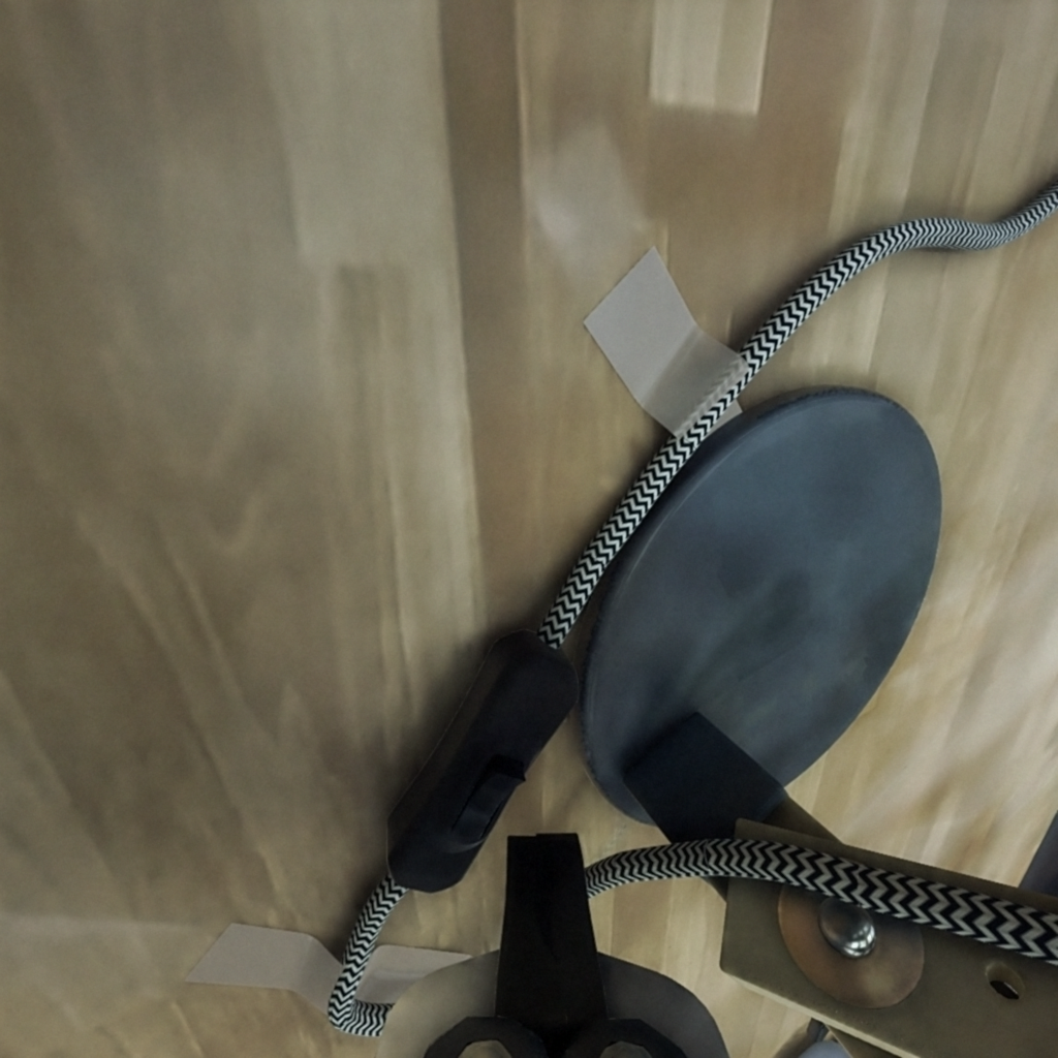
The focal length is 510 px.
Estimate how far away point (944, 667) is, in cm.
23.9
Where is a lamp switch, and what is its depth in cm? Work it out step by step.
Location: (452, 821)
Edges: (404, 887), (551, 646)
Apparent span = √((551 − 404)² + (887 − 646)²) = 282 px
Actual span ≈ 6.2 cm
Depth = focal length × actual span ÷ apparent span = 510 × 6.2 ÷ 282 = 11.2 cm
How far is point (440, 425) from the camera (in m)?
0.095
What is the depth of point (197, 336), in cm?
7.5
